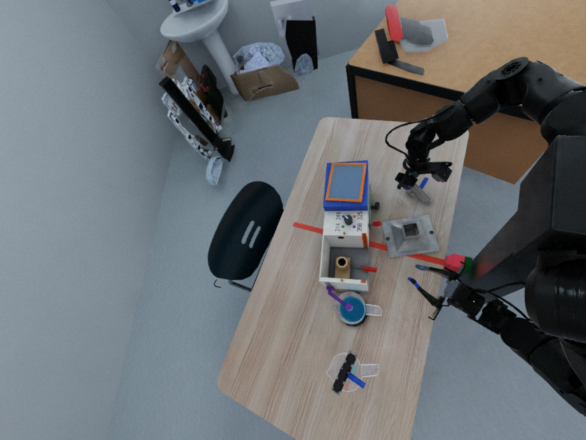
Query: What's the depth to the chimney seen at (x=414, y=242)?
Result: ~85.8 cm
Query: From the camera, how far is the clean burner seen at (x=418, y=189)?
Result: ~88.0 cm
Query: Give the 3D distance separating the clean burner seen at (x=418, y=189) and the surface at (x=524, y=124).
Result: ~64.3 cm
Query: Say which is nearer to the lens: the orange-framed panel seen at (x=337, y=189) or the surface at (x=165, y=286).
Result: the orange-framed panel seen at (x=337, y=189)
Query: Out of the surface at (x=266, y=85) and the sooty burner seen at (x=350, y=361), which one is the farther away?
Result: the surface at (x=266, y=85)
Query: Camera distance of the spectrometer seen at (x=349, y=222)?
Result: ~76.8 cm
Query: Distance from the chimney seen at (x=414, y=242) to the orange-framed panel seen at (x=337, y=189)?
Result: ~32.0 cm
